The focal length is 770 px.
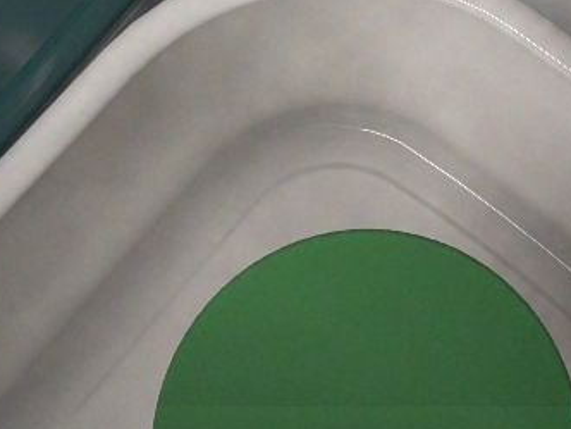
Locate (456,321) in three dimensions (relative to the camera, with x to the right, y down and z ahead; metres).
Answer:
(0.016, 0.010, 0.069)

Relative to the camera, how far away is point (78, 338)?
0.578 feet

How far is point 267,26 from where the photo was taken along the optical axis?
12.9cm

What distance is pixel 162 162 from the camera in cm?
15.2

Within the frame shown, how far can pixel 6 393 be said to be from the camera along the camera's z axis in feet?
0.56

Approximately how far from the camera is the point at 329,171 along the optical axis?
178 mm

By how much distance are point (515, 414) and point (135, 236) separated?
11.5 cm

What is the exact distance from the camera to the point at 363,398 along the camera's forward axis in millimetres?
69

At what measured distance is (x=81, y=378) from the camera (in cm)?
17.7

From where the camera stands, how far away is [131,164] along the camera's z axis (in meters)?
0.14

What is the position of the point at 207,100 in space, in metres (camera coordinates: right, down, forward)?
(-0.014, -0.021, 0.146)

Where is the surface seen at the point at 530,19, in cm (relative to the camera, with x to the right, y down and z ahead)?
(3.8, -3.1, 11.5)

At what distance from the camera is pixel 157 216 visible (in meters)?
0.17

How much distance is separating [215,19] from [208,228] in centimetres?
6.8
